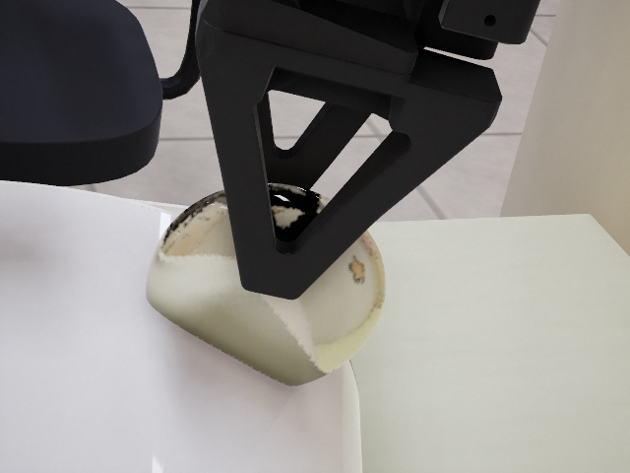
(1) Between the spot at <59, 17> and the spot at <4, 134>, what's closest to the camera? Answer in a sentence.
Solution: The spot at <4, 134> is nearer the lens.
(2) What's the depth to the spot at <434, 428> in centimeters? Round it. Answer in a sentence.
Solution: I'd estimate 73 cm.
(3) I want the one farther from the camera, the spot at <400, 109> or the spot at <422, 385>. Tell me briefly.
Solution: Looks like the spot at <422, 385>.
